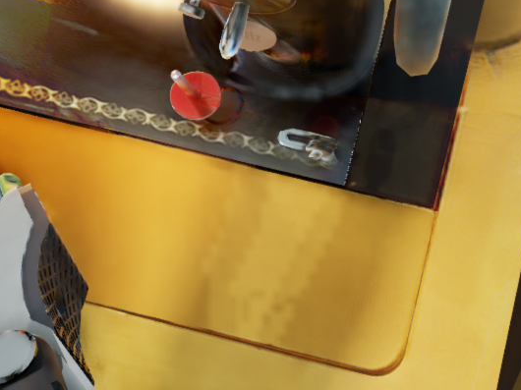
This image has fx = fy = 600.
Question: How deep is the shiny metal lever at (233, 23) relative to the fingertips, in the gripper's pointing direction? Answer in centimeters.
Answer: 10.3 centimeters

Question: What is the depth value of the spot at (422, 219)? Answer in centimeters.
Answer: 31.8 centimeters

Question: What is the depth gap between the gripper fingertips and the spot at (70, 160), along the approach direction only? Answer in centimeters.
Answer: 13.7 centimeters

Question: L/R offset to the spot at (422, 219) from the tips? Answer in centimeters.
Answer: Right: 4.1 centimeters

